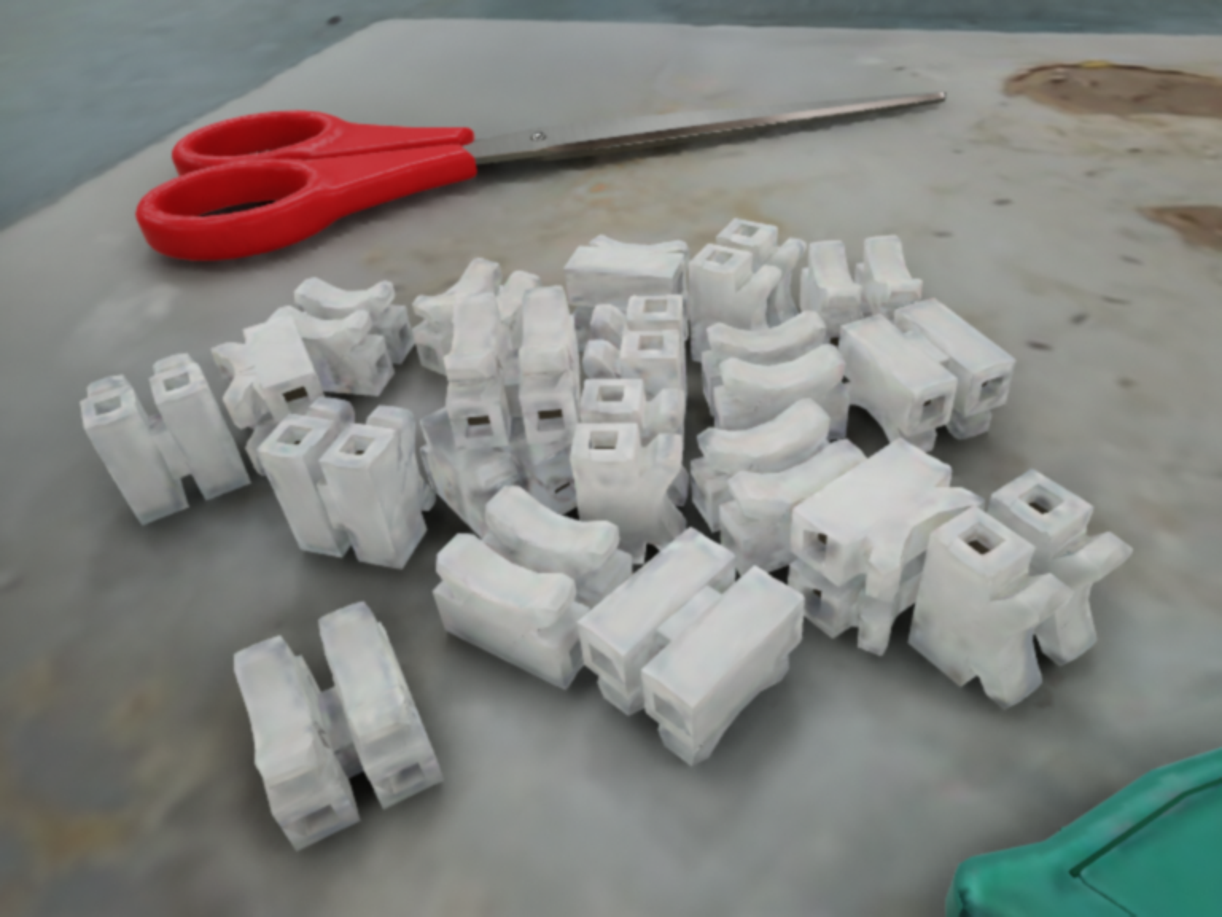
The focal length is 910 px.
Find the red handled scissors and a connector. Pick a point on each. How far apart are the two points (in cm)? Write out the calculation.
Red handled scissors: at (314, 190), depth ≈ 20.5 cm
Connector: at (330, 452), depth ≈ 11.8 cm
Difference across the image ≈ 6.7 cm
Depth difference = 20.5 − 11.8 = 8.7 cm
Distance = √(difference across the image² + depth difference²) = √(6.7² + 8.7²) = 11.0 cm
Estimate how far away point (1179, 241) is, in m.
0.175
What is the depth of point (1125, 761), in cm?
9.8
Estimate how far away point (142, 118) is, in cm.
28.8
